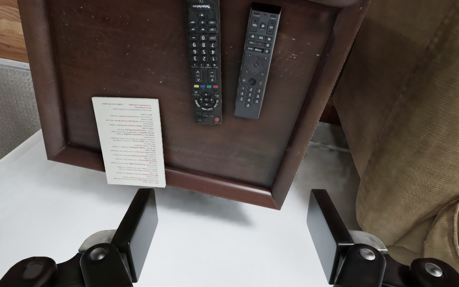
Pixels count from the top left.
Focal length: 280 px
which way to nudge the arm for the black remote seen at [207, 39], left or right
Left.

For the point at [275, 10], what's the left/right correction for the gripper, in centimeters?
Right 6.7 cm.

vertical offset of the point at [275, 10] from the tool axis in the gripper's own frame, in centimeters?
Up 8.6 cm.

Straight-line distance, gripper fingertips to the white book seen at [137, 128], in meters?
0.439 m.

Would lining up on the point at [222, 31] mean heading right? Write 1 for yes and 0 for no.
0

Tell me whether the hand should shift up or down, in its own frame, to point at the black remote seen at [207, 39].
Up.

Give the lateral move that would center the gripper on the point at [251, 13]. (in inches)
Right 1.2 in.

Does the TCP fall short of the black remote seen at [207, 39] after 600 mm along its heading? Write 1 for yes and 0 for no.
0

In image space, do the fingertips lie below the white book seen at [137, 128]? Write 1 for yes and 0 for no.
1.

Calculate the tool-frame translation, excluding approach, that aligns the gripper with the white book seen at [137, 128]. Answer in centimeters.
Left 17.8 cm, down 12.0 cm.

